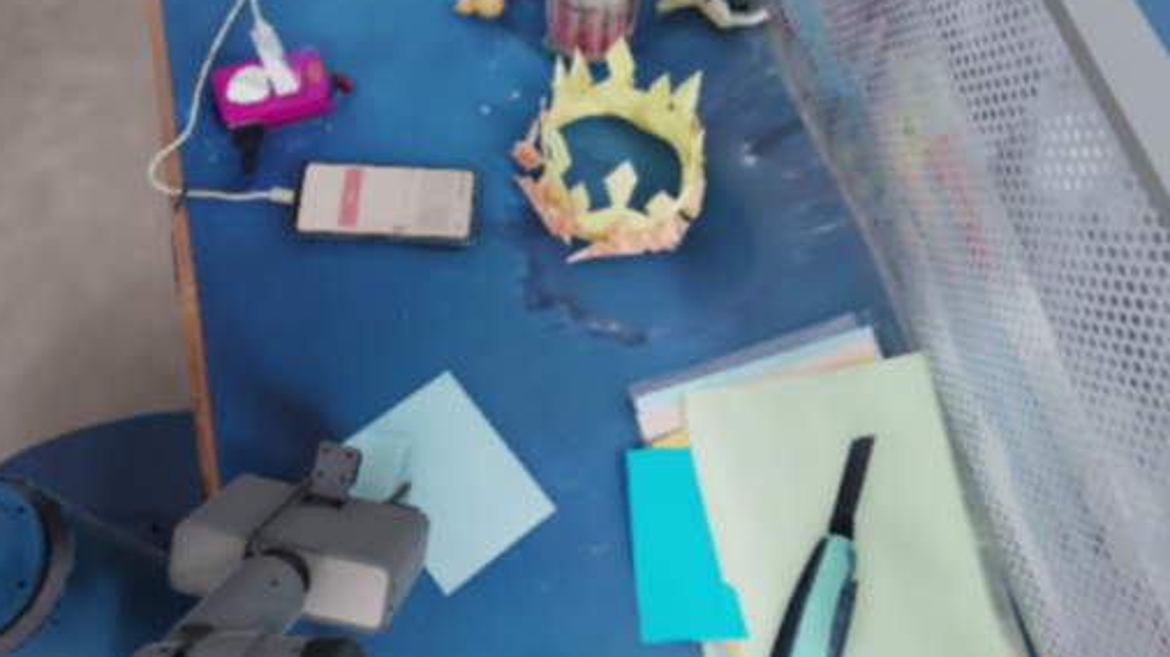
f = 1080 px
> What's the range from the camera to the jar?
Approximately 98.5cm.
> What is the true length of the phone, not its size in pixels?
16.0cm or so.
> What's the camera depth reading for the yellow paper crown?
The camera is 92.9cm from the yellow paper crown.
